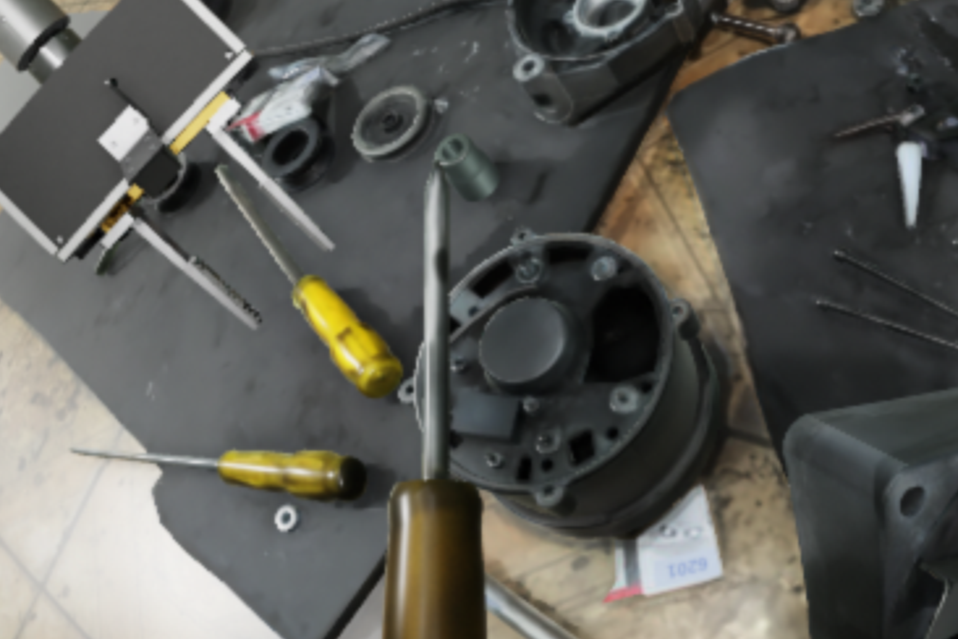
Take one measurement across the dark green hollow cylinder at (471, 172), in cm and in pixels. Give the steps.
True span ≈ 4.5 cm
Edge pixels: (441, 141), (491, 192)
Apparent span = √((491 - 441)² + (192 - 141)²) = 71 px
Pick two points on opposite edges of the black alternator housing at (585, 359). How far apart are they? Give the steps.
True span ≈ 14.1 cm
Edge pixels: (585, 233), (585, 539)
Apparent span = 539 - 233 = 306 px
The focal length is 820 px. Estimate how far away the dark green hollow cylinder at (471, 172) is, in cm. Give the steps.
Distance from the camera = focal length · true span / apparent span = 820 · 4.5 / 71 = 52.0 cm
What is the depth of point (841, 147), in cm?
41.1
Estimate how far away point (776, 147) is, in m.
0.426
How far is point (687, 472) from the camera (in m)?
0.350
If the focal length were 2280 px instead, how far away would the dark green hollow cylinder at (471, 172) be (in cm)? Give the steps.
Distance from the camera = focal length · true span / apparent span = 2280 · 4.5 / 71 = 144.5 cm
